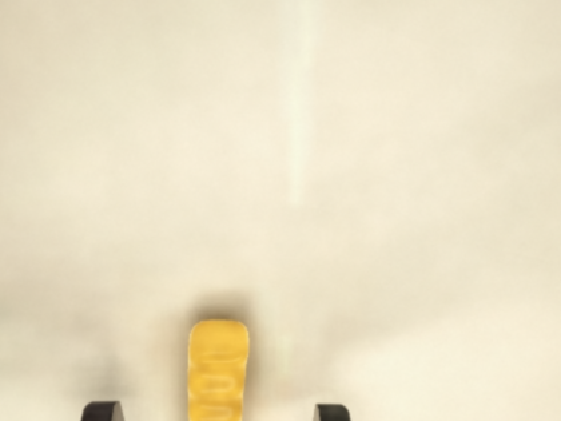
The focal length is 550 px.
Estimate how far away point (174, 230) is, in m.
0.104
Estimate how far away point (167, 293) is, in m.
0.113
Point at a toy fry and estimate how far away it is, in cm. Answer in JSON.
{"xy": [211, 364], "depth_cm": 10.9}
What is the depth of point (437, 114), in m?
0.089
